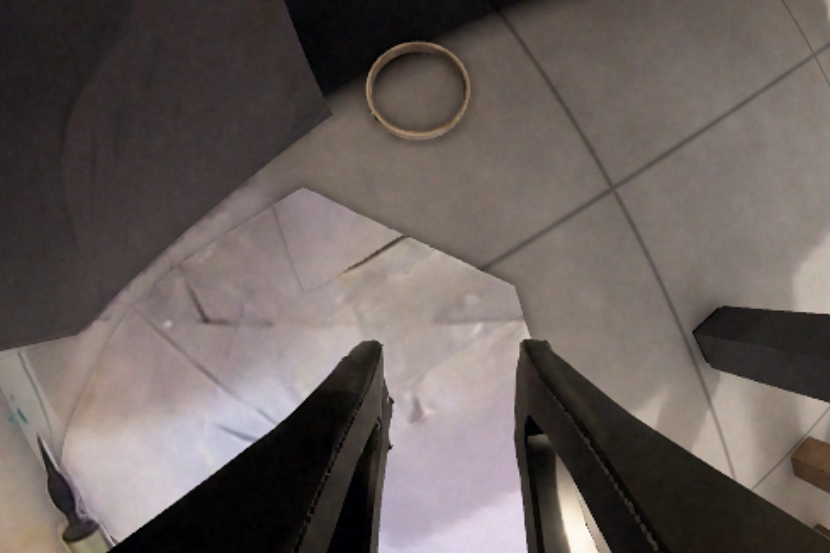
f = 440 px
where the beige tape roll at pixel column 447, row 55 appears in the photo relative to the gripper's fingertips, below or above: above
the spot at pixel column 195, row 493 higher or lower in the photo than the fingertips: lower
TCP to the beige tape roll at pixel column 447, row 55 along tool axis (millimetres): 323
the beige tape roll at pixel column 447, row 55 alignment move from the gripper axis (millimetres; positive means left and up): (-10, 41)
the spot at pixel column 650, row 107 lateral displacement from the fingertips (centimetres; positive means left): -21
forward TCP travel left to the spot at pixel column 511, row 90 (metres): 0.32
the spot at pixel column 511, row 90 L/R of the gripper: right
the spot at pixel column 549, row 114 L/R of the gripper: right
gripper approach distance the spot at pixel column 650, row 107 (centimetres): 33
